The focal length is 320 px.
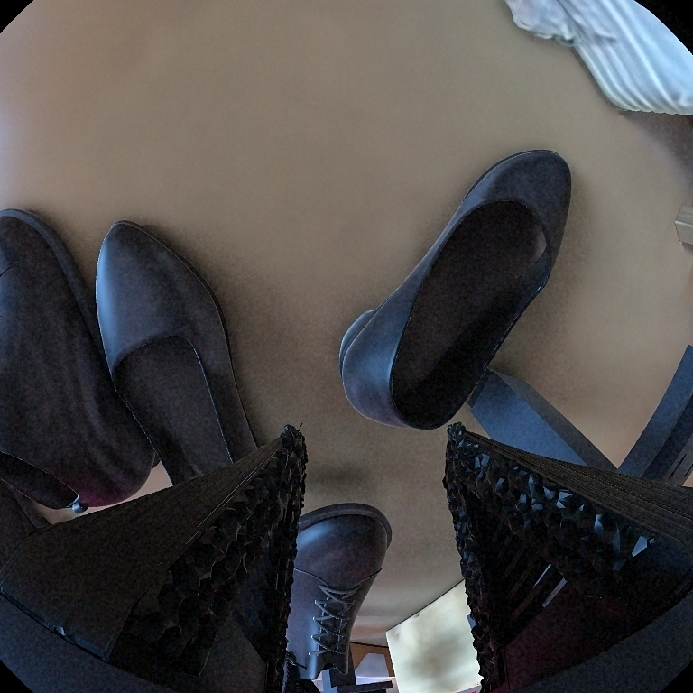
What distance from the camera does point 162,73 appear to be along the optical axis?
0.466 ft

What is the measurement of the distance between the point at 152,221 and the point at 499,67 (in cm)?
28.9

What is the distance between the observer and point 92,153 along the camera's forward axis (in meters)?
0.155

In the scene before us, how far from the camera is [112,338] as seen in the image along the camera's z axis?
174 millimetres

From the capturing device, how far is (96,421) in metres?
0.168

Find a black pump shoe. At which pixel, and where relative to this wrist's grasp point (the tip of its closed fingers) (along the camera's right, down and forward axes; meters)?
(139, 327), offset (-0.140, -0.043, 0.083)

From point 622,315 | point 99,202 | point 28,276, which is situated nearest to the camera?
point 28,276

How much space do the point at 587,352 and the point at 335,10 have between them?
0.389 metres

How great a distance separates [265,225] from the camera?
7.87 inches

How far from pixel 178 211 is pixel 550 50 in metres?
0.343

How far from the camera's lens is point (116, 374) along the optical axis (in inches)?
7.76

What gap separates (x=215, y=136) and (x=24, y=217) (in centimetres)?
17.3

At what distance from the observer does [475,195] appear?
0.584 feet

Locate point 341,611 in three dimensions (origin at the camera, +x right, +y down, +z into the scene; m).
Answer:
(-0.005, 0.242, 0.225)

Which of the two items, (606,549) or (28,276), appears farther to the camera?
(28,276)

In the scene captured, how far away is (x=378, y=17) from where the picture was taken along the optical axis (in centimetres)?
14.4

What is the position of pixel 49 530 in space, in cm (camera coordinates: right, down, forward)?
(-3.3, 2.0, 2.0)

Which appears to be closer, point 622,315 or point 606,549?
point 606,549
